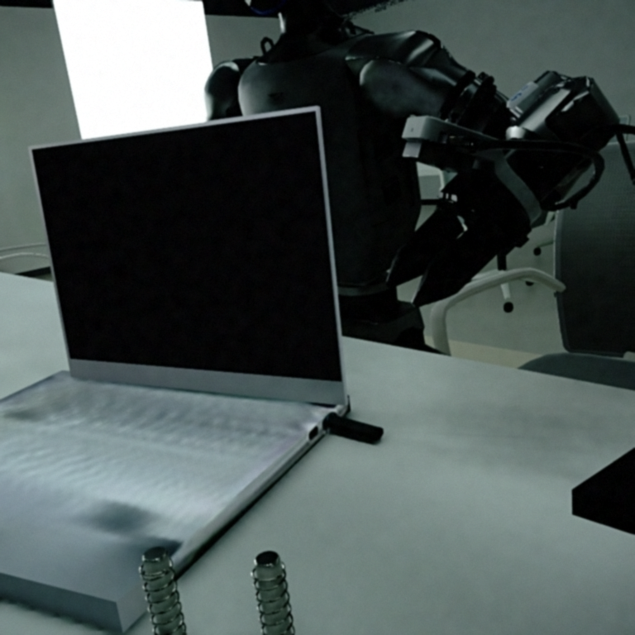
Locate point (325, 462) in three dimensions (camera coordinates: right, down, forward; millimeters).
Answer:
(6, 112, 499)

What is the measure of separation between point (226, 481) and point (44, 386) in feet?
1.118

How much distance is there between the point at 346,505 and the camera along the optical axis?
43.7cm

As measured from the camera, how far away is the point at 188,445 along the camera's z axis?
515 millimetres

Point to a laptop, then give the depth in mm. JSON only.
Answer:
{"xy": [174, 295], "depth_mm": 618}

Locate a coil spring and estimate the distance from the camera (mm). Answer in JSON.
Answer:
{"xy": [156, 613], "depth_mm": 307}

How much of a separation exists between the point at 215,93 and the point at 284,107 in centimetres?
15.2

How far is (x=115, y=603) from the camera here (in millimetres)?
339

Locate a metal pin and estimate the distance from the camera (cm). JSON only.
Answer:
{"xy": [272, 560], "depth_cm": 29.1}

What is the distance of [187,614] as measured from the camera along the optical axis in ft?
1.155

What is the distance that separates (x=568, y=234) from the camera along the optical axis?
1.365 metres

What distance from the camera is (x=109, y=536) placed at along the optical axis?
1.311ft

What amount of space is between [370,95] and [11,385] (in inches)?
21.28

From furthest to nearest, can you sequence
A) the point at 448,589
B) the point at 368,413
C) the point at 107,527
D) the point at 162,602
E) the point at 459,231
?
the point at 368,413 → the point at 459,231 → the point at 107,527 → the point at 448,589 → the point at 162,602

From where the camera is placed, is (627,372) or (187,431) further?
(627,372)

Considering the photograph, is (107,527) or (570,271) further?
(570,271)

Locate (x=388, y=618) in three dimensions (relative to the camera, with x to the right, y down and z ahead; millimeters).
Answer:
(36, 154, 331)

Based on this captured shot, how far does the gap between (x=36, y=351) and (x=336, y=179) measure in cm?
49.4

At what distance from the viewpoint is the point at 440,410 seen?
565 mm

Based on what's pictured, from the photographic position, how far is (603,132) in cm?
44.3
